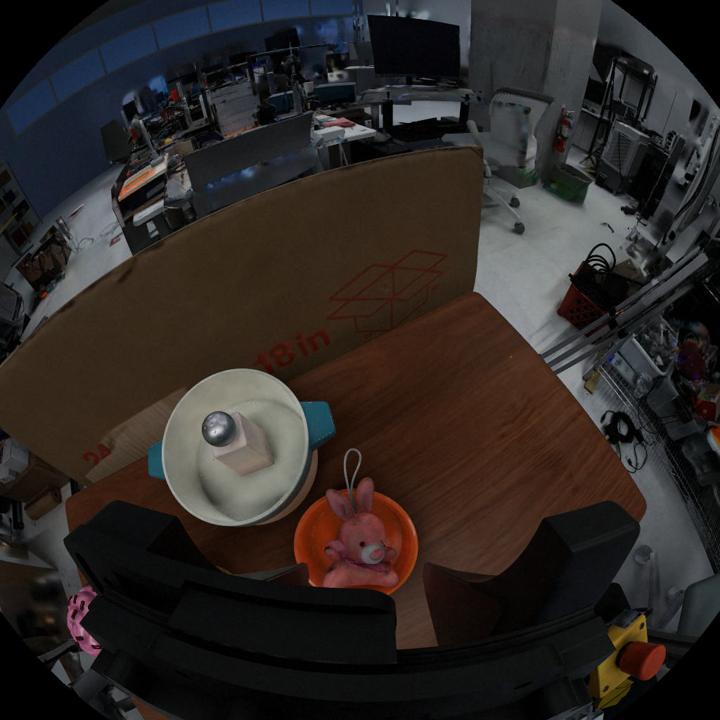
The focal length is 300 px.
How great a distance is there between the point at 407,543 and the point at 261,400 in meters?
0.18

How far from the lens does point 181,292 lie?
0.21m

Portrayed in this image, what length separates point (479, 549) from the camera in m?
0.20

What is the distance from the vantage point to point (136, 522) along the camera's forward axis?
0.04 m

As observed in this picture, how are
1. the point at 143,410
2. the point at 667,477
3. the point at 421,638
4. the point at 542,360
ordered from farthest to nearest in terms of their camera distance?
the point at 667,477 > the point at 542,360 > the point at 143,410 > the point at 421,638

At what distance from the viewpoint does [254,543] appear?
0.21 meters

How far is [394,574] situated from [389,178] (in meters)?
0.32

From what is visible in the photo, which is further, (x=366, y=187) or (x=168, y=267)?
(x=366, y=187)

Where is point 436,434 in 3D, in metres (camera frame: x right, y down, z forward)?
(0.069, 0.067, 0.260)

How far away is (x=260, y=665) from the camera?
1.9cm

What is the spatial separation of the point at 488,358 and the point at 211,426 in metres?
0.27

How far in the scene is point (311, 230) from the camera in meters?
0.24

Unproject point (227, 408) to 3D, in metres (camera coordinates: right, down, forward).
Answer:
(-0.129, 0.048, 0.273)

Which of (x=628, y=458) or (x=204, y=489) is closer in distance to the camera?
(x=204, y=489)

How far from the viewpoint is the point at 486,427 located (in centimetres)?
26.0

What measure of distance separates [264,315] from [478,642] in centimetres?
27.5

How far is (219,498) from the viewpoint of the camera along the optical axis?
0.23m
